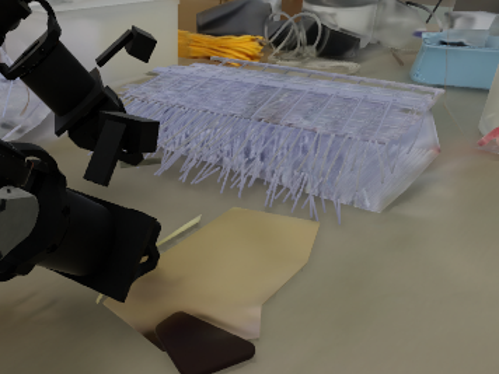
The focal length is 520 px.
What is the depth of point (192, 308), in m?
0.438
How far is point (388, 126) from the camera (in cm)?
64.8
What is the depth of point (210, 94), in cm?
75.3
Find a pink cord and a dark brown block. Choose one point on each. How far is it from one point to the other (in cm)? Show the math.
Pink cord: at (498, 132), depth ≈ 72.6 cm
Dark brown block: at (195, 348), depth ≈ 38.8 cm
Difference in the image plane ≈ 48.1 cm
Depth difference = 72.6 − 38.8 = 33.8 cm
Straight-line distance = √(difference in the image plane² + depth difference²) = √(48.1² + 33.8²) = 58.8 cm
